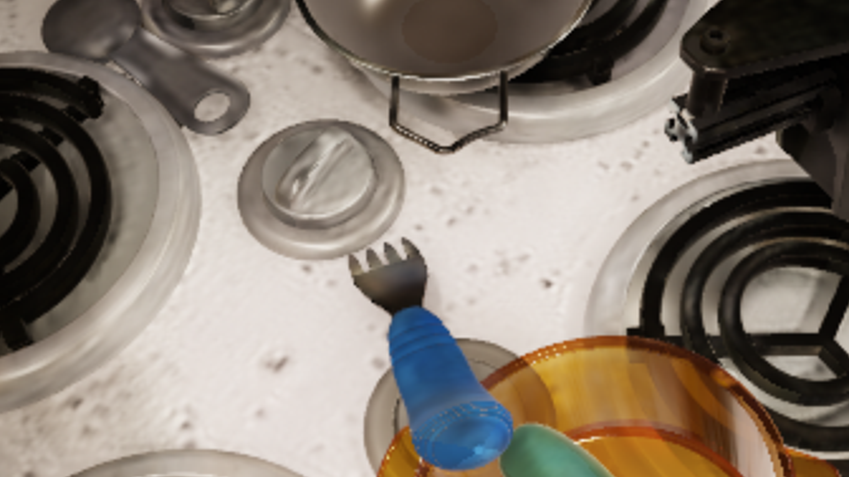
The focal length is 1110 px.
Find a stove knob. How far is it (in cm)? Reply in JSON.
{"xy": [332, 190], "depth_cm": 34.8}
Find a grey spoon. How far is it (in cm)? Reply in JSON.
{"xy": [89, 36], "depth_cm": 39.2}
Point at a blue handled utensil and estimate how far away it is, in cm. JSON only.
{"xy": [463, 420], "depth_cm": 23.5}
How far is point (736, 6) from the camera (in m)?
0.212
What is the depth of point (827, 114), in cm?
22.8
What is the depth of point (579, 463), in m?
0.271
